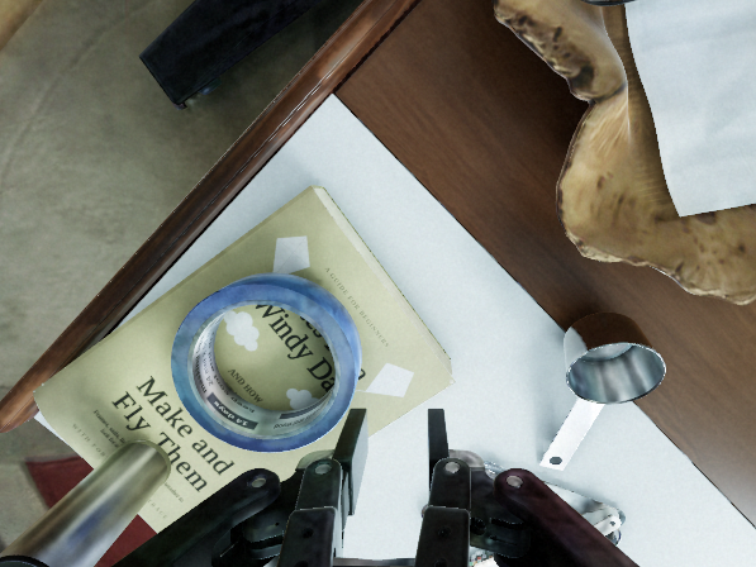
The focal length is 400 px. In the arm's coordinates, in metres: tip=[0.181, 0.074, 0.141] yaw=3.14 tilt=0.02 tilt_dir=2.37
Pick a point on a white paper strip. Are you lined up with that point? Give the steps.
White paper strip: at (717, 124)
Spot straight below the gripper: (402, 369)
Error right in the picture ~ 0.172 m
Error up in the picture ~ 0.137 m
Picture right, in the arm's axes = (cos(yaw), sin(yaw)) = (cos(3.14), sin(3.14)) = (-1.000, 0.002)
Picture up, in the arm's axes = (-sin(yaw), cos(yaw)) = (-0.002, -1.000)
Move = error right * picture right + error up * picture up = 0.172 * (-1.000, 0.002) + 0.137 * (-0.002, -1.000) = (-0.172, -0.137) m
Target = tip + move = (0.181, 0.074) + (-0.172, -0.137) = (0.009, -0.063) m
Length of the move = sqrt((-0.172)**2 + (-0.137)**2) = 0.220 m
Lined up (within 0.02 m)? 0.220 >= 0.02, so no
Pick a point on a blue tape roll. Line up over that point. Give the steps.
Blue tape roll: at (223, 423)
Spot straight below the gripper: (402, 369)
Error right in the picture ~ -0.093 m
Error up in the picture ~ -0.019 m
Picture right, in the arm's axes = (cos(yaw), sin(yaw)) = (cos(3.14), sin(3.14)) = (-1.000, 0.002)
Picture up, in the arm's axes = (-sin(yaw), cos(yaw)) = (-0.002, -1.000)
Move = error right * picture right + error up * picture up = -0.093 * (-1.000, 0.002) + (-0.019) * (-0.002, -1.000) = (0.093, 0.019) m
Target = tip + move = (0.181, 0.074) + (0.093, 0.019) = (0.274, 0.093) m
Length of the move = sqrt(0.093**2 + 0.019**2) = 0.095 m
Already lined up (within 0.02 m)? 0.095 >= 0.02, so no
